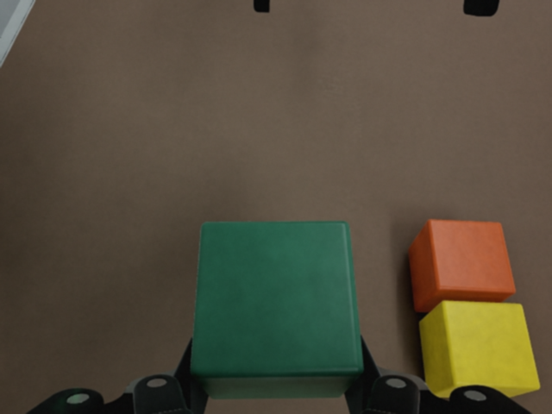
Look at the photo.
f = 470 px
> Going 3 inches along the direction the fingers point: short of the orange block at [449, 267] still? Answer yes or no.
yes
> Does the orange block at [449, 267] sit on the left-hand side of the gripper in this picture? Answer yes or no.
no
